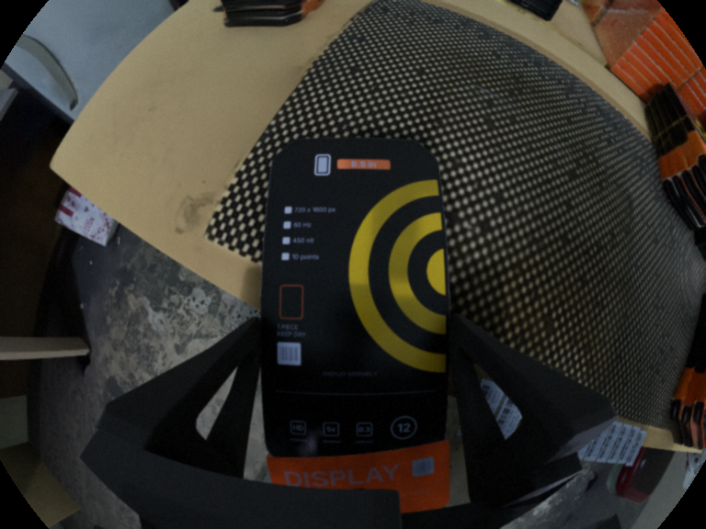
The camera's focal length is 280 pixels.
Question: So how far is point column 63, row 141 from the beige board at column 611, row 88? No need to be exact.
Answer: It's about 62 cm.

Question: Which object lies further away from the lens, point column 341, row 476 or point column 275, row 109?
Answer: Point column 275, row 109 is the farther one.

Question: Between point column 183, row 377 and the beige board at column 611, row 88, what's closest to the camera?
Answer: Point column 183, row 377, it seems.

